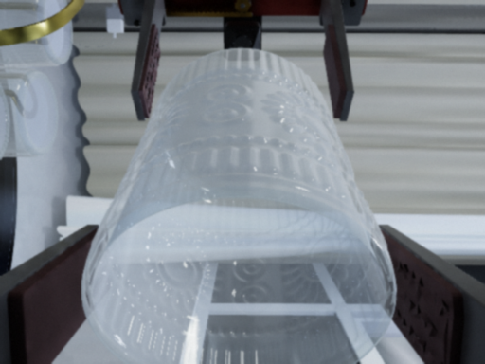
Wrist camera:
Prompt: For the fingers to point straight at the gold cup rack at [7, 37], how much horizontal and vertical travel is needed (inches)?
Response: 5.6 to the left, then 3.6 up

Prompt: Is the gold cup rack at [7, 37] still farther away than 8 inches along the line the tool tip is pointing? True or false?
Response: False.

